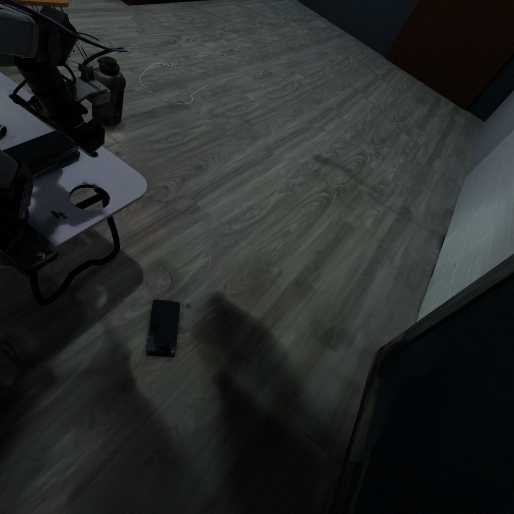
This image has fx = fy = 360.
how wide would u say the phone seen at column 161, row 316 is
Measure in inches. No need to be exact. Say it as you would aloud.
three inches

